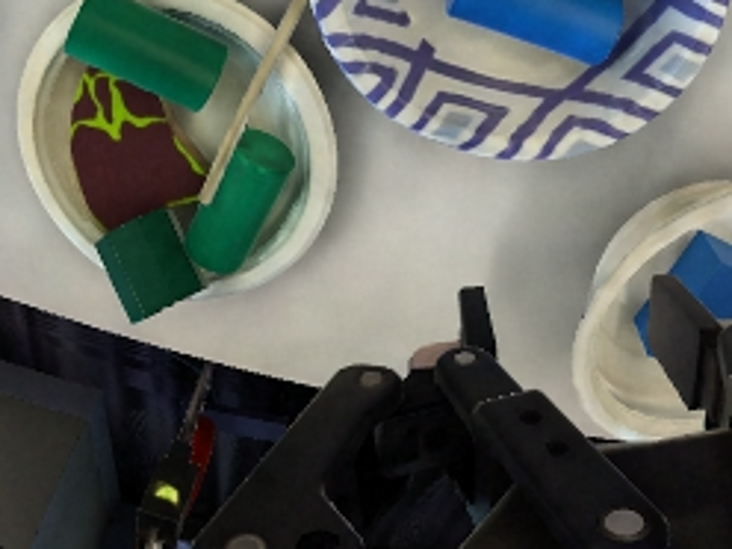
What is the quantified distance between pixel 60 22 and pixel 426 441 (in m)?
0.22

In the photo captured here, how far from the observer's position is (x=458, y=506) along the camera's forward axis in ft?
5.70

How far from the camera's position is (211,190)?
0.25 metres

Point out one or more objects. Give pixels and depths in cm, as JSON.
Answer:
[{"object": "green cylinder", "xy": [128, 39], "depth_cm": 20.7}]

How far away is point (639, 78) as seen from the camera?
20.9cm

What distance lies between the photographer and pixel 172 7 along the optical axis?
21.9cm

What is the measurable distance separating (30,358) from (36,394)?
9.6 cm

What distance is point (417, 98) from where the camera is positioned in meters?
0.22

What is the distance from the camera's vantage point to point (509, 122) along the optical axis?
0.23 meters

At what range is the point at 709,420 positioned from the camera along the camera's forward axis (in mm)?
123

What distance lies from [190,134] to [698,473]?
242 mm

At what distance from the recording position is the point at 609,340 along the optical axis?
11.95 inches

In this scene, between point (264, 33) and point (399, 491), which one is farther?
point (264, 33)

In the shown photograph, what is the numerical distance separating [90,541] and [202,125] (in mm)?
1709

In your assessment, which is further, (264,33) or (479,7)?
(264,33)

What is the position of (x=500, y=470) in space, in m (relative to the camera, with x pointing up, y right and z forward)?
(-0.033, 0.021, 0.099)

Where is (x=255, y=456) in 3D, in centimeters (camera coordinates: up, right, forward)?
(-48.9, -30.2, 164.3)

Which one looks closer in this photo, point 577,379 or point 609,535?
point 609,535
